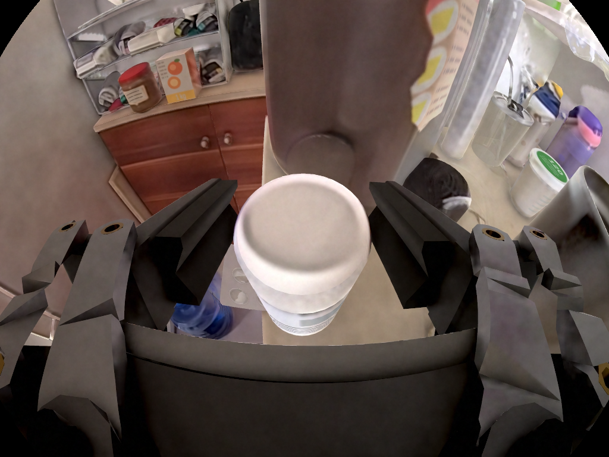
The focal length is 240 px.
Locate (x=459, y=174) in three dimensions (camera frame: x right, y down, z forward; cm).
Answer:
(20.5, -7.1, 26.8)

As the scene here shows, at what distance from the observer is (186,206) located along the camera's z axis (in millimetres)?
68

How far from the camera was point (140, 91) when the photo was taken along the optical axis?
38.0 cm

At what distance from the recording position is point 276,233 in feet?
0.297

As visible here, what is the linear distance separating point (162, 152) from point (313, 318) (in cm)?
63.7

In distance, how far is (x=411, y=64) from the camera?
0.386ft

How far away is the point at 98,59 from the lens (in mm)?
315

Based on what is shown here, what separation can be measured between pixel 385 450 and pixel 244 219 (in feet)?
0.291

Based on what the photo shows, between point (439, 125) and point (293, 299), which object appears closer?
point (293, 299)

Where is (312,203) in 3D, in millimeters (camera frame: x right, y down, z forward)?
(3, -10, 98)

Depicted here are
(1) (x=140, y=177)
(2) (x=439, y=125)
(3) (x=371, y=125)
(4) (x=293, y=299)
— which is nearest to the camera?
(4) (x=293, y=299)

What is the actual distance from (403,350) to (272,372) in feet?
0.051

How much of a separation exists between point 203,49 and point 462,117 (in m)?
0.660

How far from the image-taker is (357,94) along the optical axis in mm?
152

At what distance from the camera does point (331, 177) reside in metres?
0.233

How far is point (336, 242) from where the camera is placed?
0.089m

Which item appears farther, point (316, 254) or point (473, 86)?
point (473, 86)

